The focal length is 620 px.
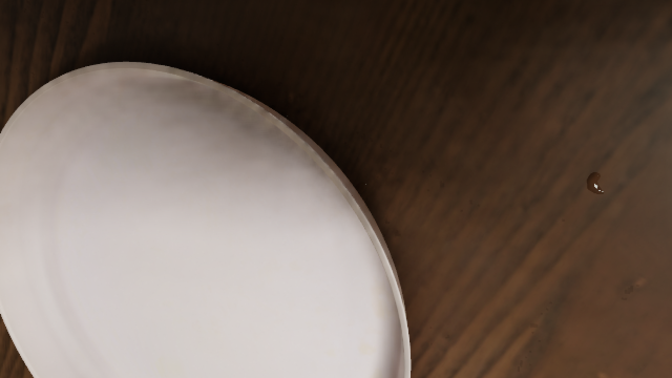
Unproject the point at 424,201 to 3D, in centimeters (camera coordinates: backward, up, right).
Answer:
(-20.0, -0.4, 2.8)

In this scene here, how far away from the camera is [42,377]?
0.276 meters

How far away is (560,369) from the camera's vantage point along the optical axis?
201mm

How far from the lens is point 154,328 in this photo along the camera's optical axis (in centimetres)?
26.2

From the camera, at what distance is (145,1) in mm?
217

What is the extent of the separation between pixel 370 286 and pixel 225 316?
6.5 centimetres

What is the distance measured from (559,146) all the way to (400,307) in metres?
0.066

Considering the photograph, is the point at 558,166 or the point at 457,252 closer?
the point at 558,166

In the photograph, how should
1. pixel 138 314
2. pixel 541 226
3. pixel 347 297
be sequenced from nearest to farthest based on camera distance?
pixel 541 226 < pixel 347 297 < pixel 138 314

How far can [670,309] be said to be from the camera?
0.181m

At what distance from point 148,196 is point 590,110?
0.522 ft

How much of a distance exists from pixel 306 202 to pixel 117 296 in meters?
0.106

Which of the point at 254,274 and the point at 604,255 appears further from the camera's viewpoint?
the point at 254,274

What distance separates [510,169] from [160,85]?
12.2 centimetres

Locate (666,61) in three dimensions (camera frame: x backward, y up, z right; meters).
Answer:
(-0.161, 0.033, 0.085)

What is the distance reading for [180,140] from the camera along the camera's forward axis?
22.5 centimetres

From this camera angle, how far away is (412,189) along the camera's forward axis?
0.658ft

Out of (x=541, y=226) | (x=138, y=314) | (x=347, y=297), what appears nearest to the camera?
(x=541, y=226)

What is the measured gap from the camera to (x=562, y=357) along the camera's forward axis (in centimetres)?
19.9

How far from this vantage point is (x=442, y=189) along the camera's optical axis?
0.196 meters

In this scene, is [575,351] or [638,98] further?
[575,351]

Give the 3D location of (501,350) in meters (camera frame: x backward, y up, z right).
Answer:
(-0.207, -0.053, 0.055)
